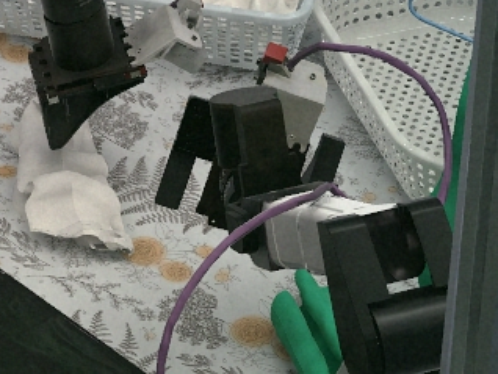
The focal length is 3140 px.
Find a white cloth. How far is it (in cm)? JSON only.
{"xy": [54, 199], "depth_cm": 294.0}
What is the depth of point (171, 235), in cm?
294.1
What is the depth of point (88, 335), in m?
2.829
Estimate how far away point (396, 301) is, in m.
2.287
